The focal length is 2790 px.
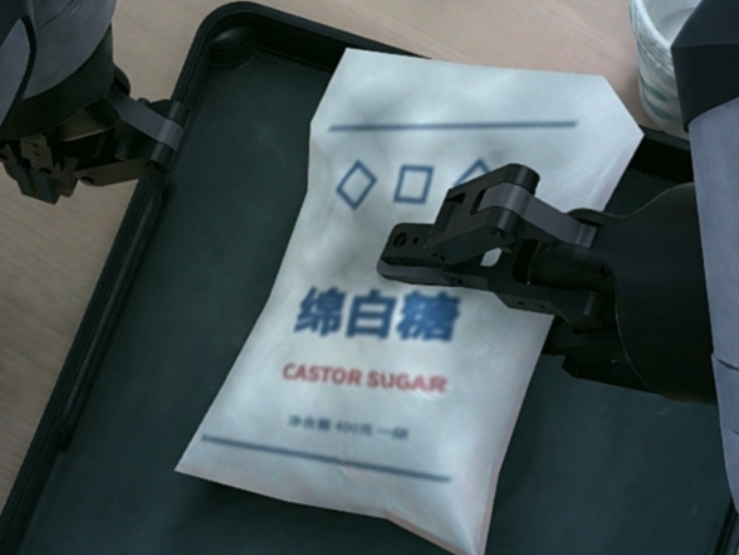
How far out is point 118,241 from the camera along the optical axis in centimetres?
112.3

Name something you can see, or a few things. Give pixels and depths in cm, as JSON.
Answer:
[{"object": "white bag", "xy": [439, 423], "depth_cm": 99.2}]

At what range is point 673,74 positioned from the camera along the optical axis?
1094 mm

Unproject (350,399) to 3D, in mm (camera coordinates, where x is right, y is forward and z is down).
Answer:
(-7, 1009, 44)

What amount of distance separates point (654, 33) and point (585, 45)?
0.110 m

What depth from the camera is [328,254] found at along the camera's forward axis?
1048 millimetres

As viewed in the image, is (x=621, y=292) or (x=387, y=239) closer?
(x=621, y=292)

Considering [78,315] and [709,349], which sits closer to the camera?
[709,349]

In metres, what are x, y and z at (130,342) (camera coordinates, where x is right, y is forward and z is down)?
(-0.098, 1.140, 0.027)

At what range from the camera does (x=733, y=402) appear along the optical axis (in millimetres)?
773

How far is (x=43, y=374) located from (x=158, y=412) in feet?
0.169

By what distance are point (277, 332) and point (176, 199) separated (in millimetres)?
134

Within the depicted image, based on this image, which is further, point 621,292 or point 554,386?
point 554,386

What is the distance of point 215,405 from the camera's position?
3.462ft

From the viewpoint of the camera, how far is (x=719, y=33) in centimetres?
74.2

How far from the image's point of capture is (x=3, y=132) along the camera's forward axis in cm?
83.3

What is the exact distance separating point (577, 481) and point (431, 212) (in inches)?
5.95

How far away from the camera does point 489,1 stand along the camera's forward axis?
46.99 inches
